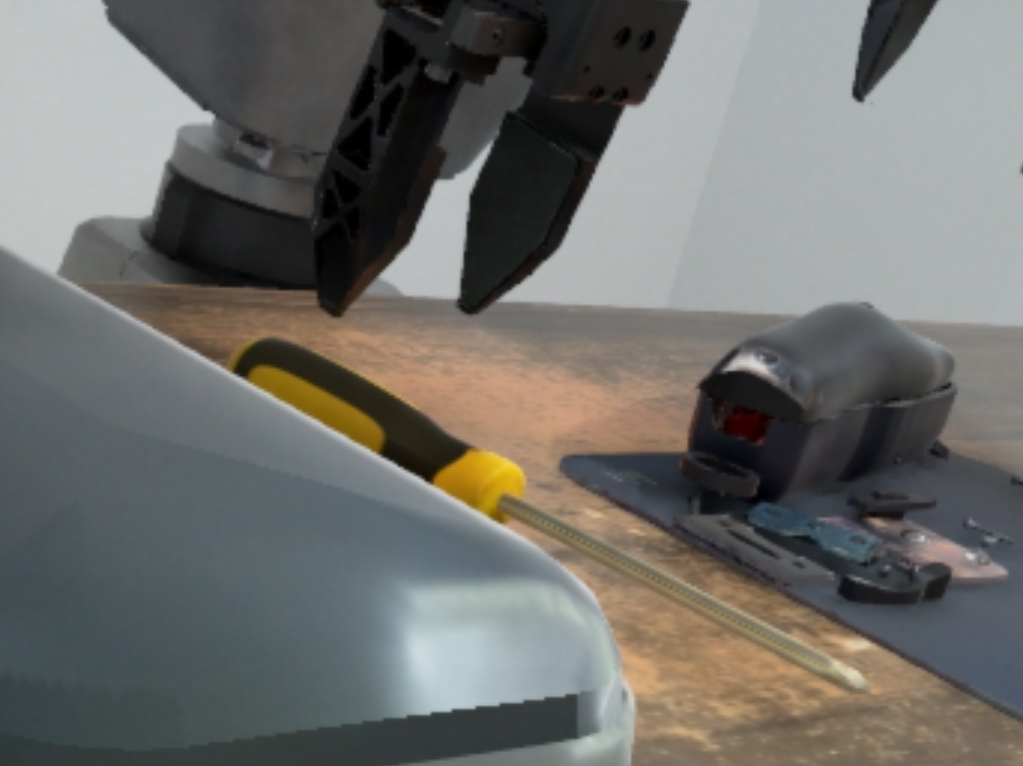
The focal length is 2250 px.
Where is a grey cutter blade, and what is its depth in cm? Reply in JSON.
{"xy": [761, 549], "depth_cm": 61.5}
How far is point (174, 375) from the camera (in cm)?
46.7
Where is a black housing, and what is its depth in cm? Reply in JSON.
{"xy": [770, 465], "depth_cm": 64.0}
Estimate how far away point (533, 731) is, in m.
0.390
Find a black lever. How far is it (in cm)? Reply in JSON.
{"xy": [859, 590], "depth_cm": 59.2}
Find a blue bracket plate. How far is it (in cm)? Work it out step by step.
Position in the image: (845, 546)
Edge pixels: (754, 507), (871, 553)
Size in the image = sqrt((871 - 754)^2 + (553 - 507)^2) = 126 px
Real size ≈ 3.6 cm
Depth = focal length * real size / size in the image = 2250 * 3.6 / 126 = 64.3 cm
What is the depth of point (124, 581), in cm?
35.3
